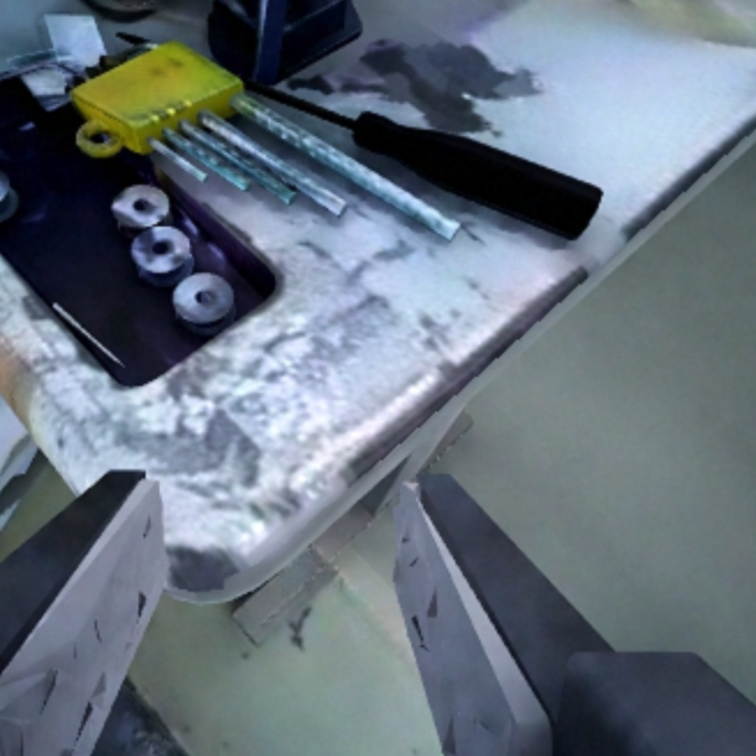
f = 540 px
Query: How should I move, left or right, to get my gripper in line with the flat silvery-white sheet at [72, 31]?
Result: Pretty sure it's left.
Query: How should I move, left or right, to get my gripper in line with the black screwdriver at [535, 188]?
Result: Pretty sure it's right.
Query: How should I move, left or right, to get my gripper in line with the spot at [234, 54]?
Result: Pretty sure it's left.
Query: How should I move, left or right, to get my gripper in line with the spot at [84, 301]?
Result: Pretty sure it's left.
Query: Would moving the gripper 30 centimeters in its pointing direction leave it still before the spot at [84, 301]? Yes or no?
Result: No.
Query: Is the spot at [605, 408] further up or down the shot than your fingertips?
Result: In the shot, the spot at [605, 408] appears further up.
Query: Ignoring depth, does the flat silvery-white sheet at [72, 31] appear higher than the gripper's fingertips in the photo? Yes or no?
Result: Yes.
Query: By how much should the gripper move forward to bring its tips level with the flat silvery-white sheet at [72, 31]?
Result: Still 0.219 meters.
